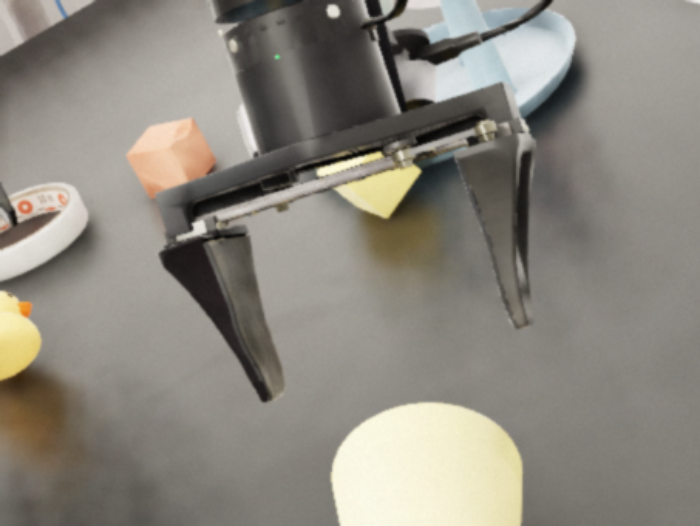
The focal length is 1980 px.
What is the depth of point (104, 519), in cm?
93.3
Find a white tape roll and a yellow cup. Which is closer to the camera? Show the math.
White tape roll: at (27, 208), depth ~ 128.5 cm
Yellow cup: at (441, 494), depth ~ 73.0 cm
Depths: 73.0 < 128.5
Closer to the camera: yellow cup
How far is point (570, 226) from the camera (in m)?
0.997
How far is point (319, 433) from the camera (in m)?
0.922
